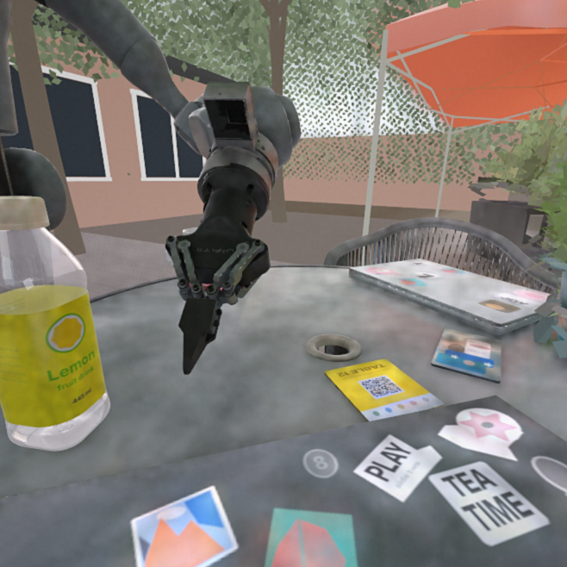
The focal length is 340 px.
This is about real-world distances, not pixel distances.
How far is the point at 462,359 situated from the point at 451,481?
0.217m

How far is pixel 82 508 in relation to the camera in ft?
0.598

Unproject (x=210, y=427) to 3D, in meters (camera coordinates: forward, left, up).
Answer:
(0.282, 0.060, -0.121)

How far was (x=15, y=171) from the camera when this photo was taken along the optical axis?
0.592 metres

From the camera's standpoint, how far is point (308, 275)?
0.730 m

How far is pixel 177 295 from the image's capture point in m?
0.592

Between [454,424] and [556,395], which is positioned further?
[556,395]

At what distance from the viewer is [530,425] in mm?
251

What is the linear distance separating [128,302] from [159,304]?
0.175 ft

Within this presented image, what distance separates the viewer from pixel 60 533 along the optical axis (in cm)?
16.9

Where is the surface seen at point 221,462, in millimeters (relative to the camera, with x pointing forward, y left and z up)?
(214, 39, -114)

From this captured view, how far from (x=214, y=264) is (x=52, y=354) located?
0.430ft

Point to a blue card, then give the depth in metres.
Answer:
(475, 352), 0.405 metres

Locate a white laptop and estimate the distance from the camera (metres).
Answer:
(501, 303), 0.527 metres

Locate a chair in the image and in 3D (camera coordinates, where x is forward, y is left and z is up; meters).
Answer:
(342,251), at (1.030, -0.179, 0.095)

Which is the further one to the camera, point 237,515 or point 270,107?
point 270,107

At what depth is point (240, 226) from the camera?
1.032ft

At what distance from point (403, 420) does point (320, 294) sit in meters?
0.368

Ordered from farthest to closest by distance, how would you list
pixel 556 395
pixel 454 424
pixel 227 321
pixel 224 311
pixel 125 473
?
pixel 224 311, pixel 227 321, pixel 556 395, pixel 454 424, pixel 125 473

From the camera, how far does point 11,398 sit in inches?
9.26
